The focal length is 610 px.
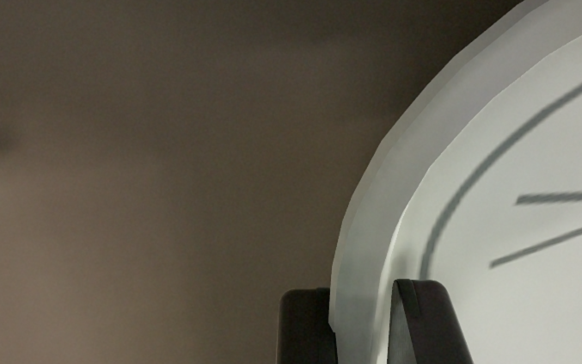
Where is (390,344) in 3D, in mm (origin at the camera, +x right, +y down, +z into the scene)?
(13, 21, 80)

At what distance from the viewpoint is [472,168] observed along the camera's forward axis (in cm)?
7.2

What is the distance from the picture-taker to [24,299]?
0.116 metres

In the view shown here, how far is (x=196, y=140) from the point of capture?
108 millimetres

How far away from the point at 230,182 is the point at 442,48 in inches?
1.85

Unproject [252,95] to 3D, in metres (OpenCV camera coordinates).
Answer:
(-0.007, -0.015, 0.106)

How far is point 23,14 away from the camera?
8.7 cm

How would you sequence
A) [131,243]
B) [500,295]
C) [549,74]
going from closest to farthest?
[549,74] → [500,295] → [131,243]

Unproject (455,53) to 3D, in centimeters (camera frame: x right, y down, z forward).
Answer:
(3.1, -2.4, 11.5)

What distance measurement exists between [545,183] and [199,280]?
7.5 cm

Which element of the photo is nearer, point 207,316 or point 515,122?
point 515,122

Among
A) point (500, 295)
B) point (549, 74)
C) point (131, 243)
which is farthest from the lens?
point (131, 243)

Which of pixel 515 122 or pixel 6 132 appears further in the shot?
pixel 6 132

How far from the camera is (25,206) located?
0.344 feet

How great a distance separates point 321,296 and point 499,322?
1.54 inches

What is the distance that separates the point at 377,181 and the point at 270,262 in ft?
0.266

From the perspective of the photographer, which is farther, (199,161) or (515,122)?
(199,161)

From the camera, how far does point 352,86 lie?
0.367 feet

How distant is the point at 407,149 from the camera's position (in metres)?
0.052

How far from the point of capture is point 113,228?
11.3 cm

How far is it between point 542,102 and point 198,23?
53 millimetres

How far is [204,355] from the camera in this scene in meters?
0.143

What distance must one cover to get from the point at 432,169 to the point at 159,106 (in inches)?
2.01
